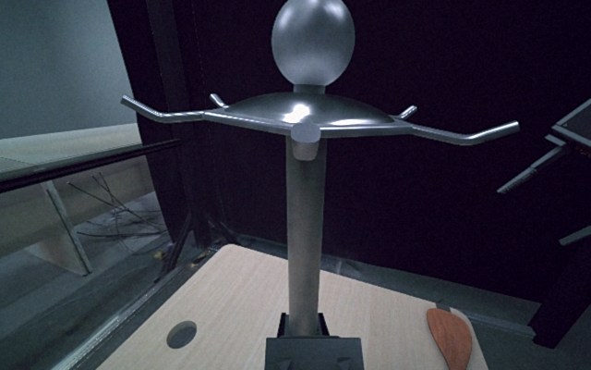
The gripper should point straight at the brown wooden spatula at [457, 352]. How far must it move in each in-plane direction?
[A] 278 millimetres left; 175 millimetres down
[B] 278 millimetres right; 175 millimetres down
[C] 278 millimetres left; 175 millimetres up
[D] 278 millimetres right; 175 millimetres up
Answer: B
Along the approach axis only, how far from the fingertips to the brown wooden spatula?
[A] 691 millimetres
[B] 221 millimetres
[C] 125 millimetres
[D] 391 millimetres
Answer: B
